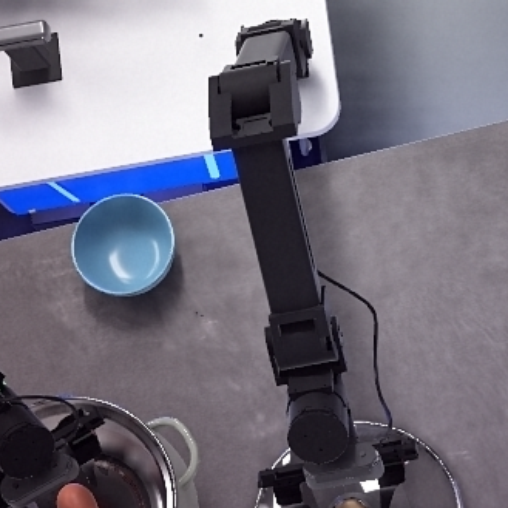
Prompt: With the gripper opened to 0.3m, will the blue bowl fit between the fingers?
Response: Yes

